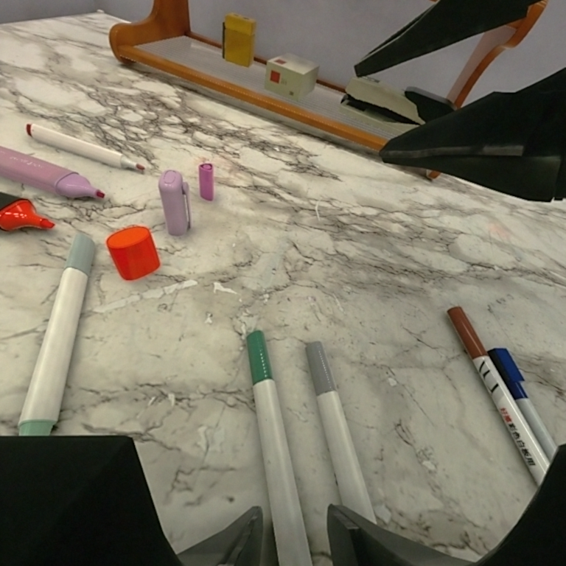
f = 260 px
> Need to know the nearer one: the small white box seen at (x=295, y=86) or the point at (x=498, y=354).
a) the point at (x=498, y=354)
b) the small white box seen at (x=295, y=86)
a
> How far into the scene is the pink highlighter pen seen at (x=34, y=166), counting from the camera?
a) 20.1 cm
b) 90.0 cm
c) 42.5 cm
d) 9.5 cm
a
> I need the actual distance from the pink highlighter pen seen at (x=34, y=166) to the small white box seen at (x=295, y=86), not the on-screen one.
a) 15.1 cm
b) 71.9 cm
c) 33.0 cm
c
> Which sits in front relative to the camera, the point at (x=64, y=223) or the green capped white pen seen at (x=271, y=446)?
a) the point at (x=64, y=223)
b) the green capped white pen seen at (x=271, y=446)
b
